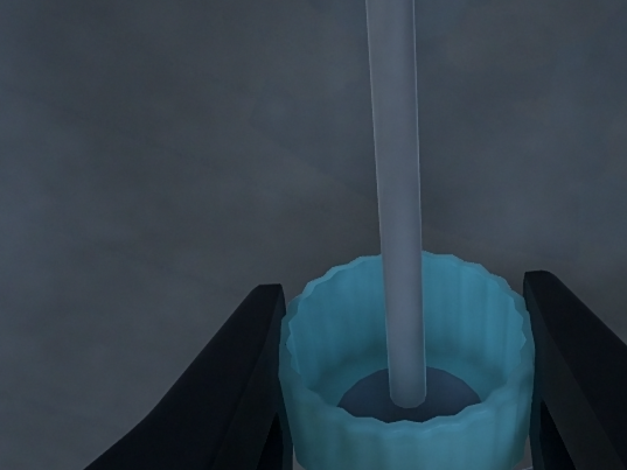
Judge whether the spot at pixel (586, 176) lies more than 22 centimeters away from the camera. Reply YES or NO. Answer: NO.
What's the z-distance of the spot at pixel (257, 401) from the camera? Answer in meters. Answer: 0.097 meters.
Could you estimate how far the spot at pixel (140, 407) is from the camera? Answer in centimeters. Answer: 20.4 centimeters.
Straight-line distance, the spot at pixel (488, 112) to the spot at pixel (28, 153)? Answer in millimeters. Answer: 73 millimeters.
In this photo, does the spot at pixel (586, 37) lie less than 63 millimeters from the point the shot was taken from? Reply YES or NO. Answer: NO.
